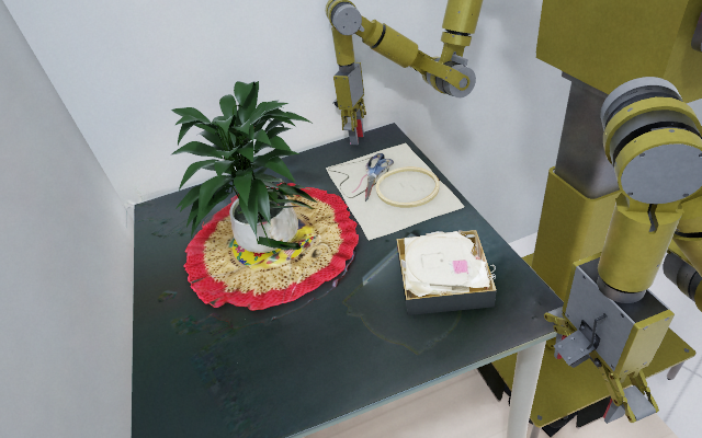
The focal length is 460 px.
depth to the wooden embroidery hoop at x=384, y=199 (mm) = 1103
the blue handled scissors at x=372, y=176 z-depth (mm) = 1184
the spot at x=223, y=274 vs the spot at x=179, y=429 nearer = spot at x=179, y=429
